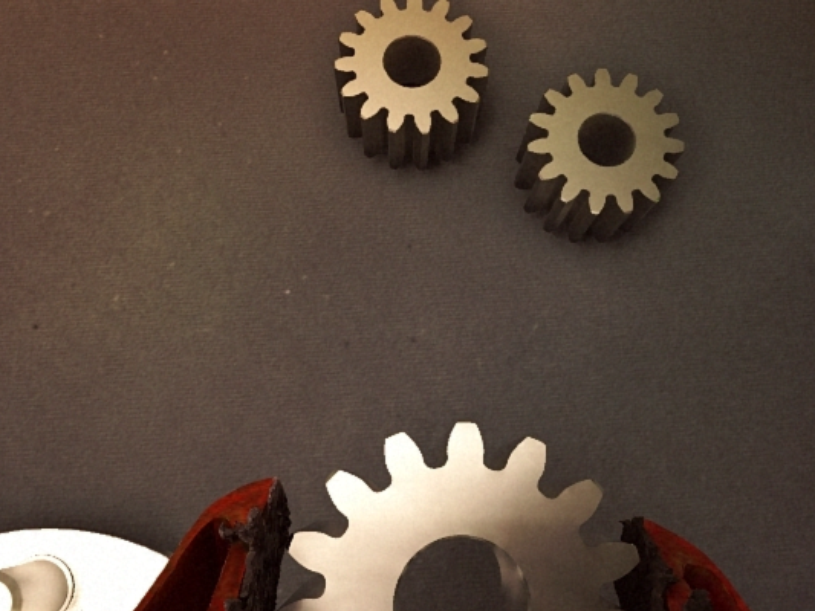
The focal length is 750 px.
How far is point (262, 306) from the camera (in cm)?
21.5
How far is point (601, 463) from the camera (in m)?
0.208
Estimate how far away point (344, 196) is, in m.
0.222
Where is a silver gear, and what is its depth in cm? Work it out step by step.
Position in the image: (350, 598)
Edges: (289, 539), (611, 539)
Size in pixels = 611 - 289 = 322 px
True size ≈ 3.9 cm
Depth = focal length · true size / size in pixels = 750 · 3.9 / 322 = 9.1 cm
